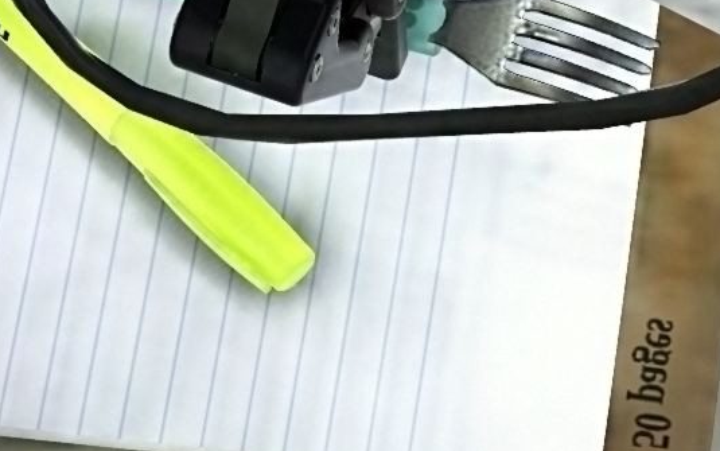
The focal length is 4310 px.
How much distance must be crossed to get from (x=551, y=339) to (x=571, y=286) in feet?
0.044

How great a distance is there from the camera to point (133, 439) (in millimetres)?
913

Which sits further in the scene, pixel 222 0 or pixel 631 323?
pixel 631 323

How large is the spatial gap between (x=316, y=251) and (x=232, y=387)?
0.120ft

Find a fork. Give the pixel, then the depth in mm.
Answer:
(429,20), 919 mm

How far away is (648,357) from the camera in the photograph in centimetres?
91.8

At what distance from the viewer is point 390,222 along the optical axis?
3.062 feet

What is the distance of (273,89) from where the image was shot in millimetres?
817

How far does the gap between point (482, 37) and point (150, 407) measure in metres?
0.106

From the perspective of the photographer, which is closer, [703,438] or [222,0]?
[222,0]

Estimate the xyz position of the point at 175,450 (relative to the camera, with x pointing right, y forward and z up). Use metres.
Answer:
(-0.039, 0.915, -0.048)

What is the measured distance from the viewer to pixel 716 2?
2.402 ft

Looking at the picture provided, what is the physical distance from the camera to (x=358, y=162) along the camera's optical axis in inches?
37.00

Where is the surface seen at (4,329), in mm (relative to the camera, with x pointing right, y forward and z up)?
(-76, 925, -22)

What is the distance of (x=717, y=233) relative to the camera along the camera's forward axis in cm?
93.1

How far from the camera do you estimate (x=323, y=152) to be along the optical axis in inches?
37.05

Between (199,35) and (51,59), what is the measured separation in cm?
12.7
